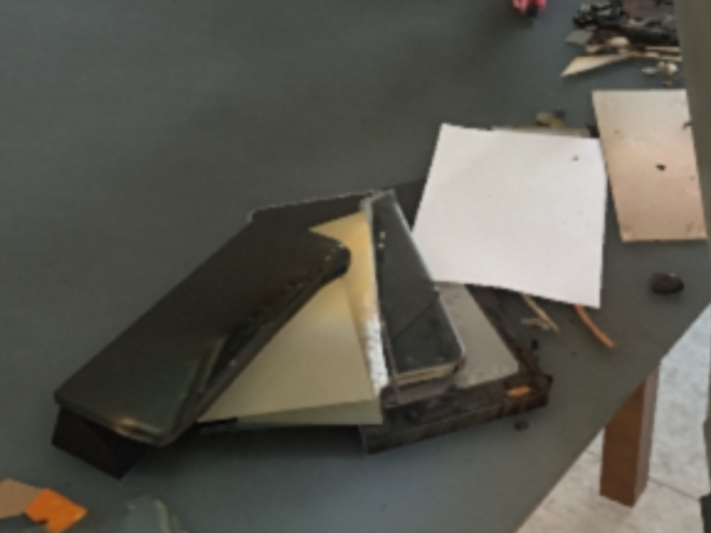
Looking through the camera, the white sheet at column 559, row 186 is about 647 mm away.
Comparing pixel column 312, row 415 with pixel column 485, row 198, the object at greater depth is pixel column 485, row 198.
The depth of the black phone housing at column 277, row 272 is 556 mm.
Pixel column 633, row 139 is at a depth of 682 mm.
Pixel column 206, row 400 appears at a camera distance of 491 mm.
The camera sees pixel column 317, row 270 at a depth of 556 mm.
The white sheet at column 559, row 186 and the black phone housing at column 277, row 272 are 169 mm apart.
